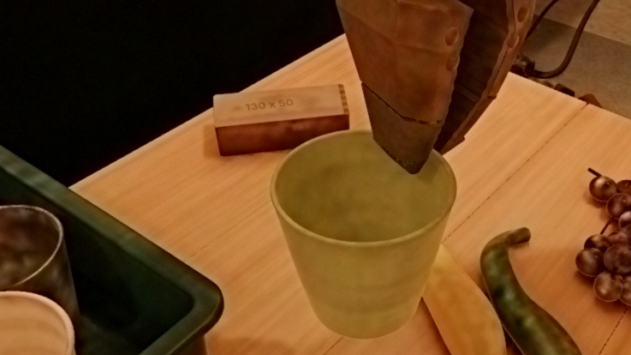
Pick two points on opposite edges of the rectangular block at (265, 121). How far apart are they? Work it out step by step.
True size ≈ 12.2 cm
Endpoints: (214, 126), (349, 113)
Size in the image = √((349 - 214)² + (126 - 113)²) = 136 px
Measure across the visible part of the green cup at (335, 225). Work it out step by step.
True size ≈ 7.4 cm
Endpoints: (273, 205), (435, 258)
Size in the image = √((435 - 273)² + (258 - 205)²) = 170 px
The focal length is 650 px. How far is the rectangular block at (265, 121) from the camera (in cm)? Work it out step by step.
Depth = focal length · true size / size in the image = 650 · 12.2 / 136 = 58.3 cm
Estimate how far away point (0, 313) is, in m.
0.363
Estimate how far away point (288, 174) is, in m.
0.295
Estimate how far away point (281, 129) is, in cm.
59.3
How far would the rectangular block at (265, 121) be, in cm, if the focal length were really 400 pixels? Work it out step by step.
Depth = focal length · true size / size in the image = 400 · 12.2 / 136 = 35.9 cm
